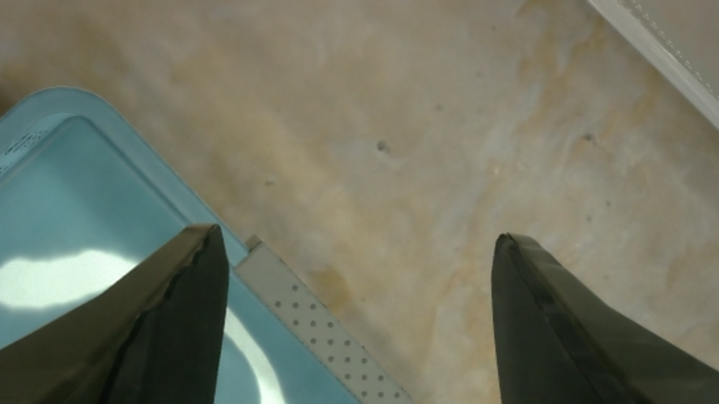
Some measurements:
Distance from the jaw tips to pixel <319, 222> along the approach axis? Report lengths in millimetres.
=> 111 mm
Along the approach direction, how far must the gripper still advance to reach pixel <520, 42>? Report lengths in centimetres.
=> 17.2 cm
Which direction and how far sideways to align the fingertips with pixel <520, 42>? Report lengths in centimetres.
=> 6.1 cm right
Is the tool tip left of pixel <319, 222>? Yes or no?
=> no
